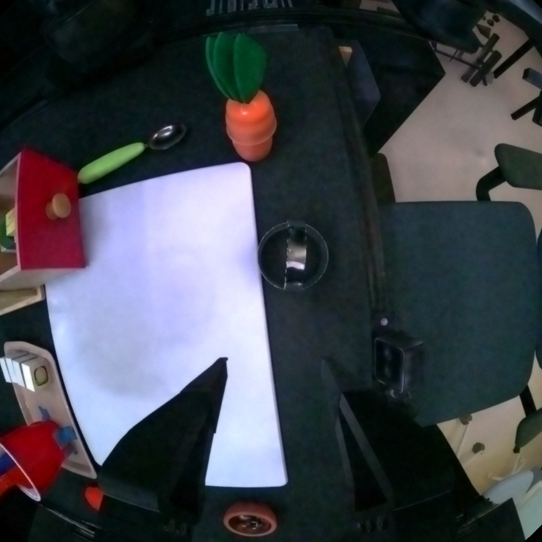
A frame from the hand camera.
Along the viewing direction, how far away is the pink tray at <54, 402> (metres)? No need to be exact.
0.24 m
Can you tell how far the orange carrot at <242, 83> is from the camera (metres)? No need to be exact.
0.13 m
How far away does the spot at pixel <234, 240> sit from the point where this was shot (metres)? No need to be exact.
0.23 m
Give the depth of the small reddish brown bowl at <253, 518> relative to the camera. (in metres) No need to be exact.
0.22 m
